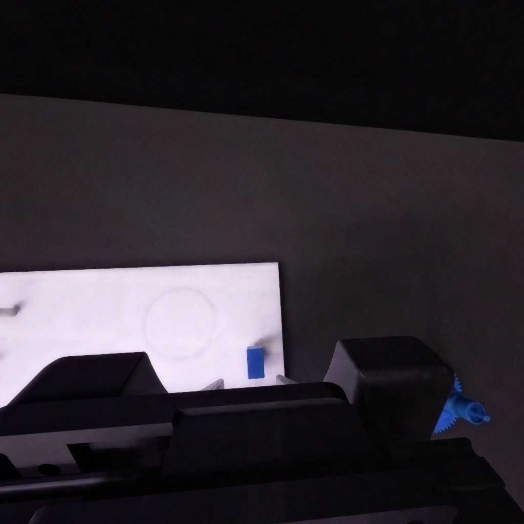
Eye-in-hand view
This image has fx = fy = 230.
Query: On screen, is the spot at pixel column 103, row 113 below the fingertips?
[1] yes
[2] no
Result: 2
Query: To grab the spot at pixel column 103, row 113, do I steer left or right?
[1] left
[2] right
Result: 1
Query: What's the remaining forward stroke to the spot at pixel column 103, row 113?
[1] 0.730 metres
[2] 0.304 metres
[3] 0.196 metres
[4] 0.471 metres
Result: 3
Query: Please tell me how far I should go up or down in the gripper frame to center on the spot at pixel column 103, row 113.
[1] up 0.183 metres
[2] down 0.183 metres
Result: 1
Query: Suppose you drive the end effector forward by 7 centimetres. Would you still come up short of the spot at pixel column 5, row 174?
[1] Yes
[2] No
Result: 1
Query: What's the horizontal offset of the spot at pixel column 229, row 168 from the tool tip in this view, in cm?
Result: left 1.5 centimetres
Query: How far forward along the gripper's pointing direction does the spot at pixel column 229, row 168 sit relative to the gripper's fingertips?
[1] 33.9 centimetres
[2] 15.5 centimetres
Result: 2
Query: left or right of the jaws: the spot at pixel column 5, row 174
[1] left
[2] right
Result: 1
